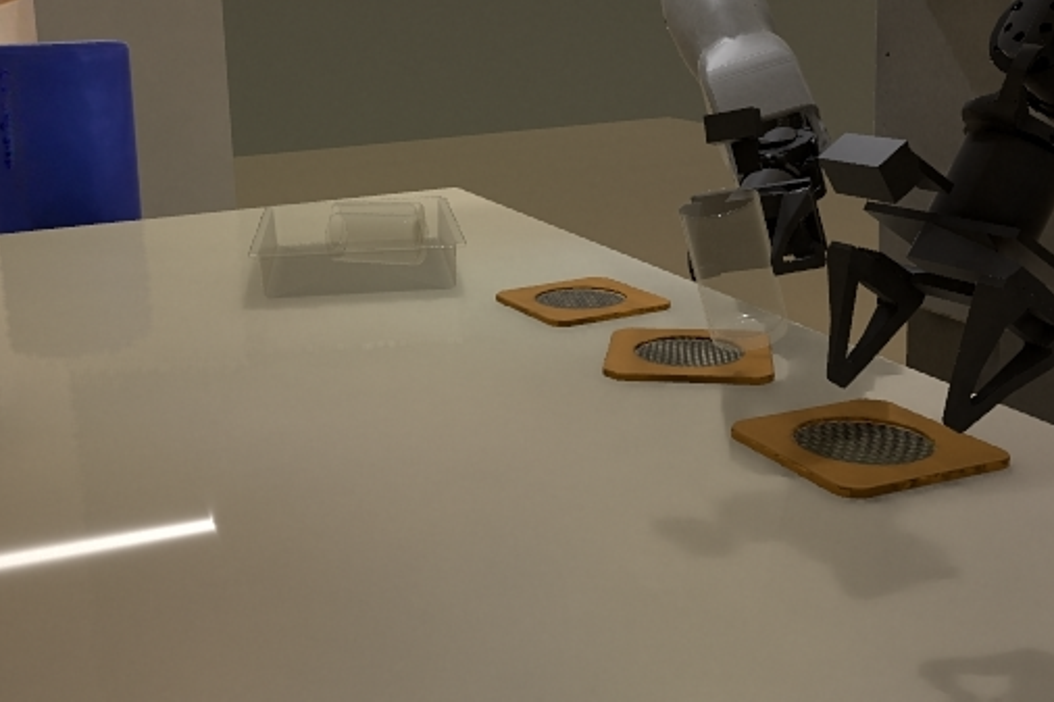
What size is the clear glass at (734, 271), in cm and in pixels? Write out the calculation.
Actual span: about 13.2 cm
Edges: (715, 189), (753, 349)
Apparent span = sqrt((753 - 715)^2 + (349 - 189)^2) = 164 px
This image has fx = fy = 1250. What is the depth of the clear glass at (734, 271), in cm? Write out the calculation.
Depth = focal length * actual span / apparent span = 1250 * 13.2 / 164 = 100.6 cm
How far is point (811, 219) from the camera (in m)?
1.023
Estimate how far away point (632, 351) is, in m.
1.155
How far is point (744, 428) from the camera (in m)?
0.950
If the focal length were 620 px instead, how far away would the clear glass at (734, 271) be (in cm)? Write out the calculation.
Depth = focal length * actual span / apparent span = 620 * 13.2 / 164 = 49.9 cm
